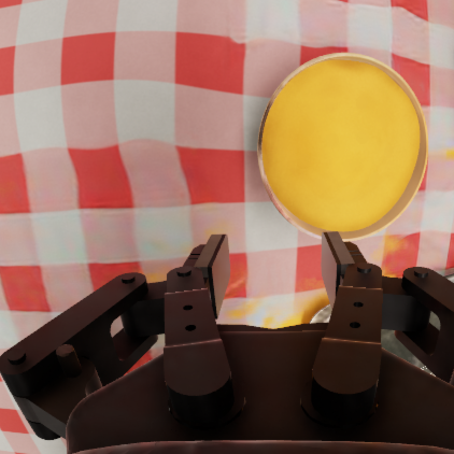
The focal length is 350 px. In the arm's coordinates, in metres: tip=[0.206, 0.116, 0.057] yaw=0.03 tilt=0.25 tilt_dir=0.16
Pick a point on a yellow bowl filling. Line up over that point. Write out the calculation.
Yellow bowl filling: at (324, 213)
Where the gripper would land: (239, 204)
Offset right in the image ≈ 0.048 m
Offset up in the image ≈ 0.001 m
Image right, in the arm's axes = (cos(yaw), sin(yaw)) = (cos(0.03), sin(0.03)) = (1.000, 0.030)
Image up, in the arm's axes = (-sin(yaw), cos(yaw)) = (-0.030, 1.000)
Move = offset right × image right + offset up × image up = 0.048 × (1.000, 0.030) + 0.001 × (-0.030, 1.000) = (0.048, 0.002) m
Goal = tip + move = (0.206, 0.116) + (0.048, 0.002) = (0.254, 0.118) m
Length of the move = √(0.048² + 0.002²) = 0.048 m
Already lined up (within 0.02 m)? 0.048 ≥ 0.02, so no
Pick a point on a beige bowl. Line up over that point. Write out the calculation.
Beige bowl: at (408, 196)
Where the gripper would land: (239, 204)
Offset right in the image ≈ 0.106 m
Offset up in the image ≈ 0.010 m
Image right, in the arm's axes = (cos(yaw), sin(yaw)) = (cos(0.03), sin(0.03)) = (1.000, 0.030)
Image up, in the arm's axes = (-sin(yaw), cos(yaw)) = (-0.030, 1.000)
Move = offset right × image right + offset up × image up = 0.106 × (1.000, 0.030) + 0.010 × (-0.030, 1.000) = (0.106, 0.013) m
Goal = tip + move = (0.206, 0.116) + (0.106, 0.013) = (0.312, 0.129) m
Length of the move = √(0.106² + 0.013²) = 0.107 m
Already lined up (within 0.02 m)? 0.107 ≥ 0.02, so no
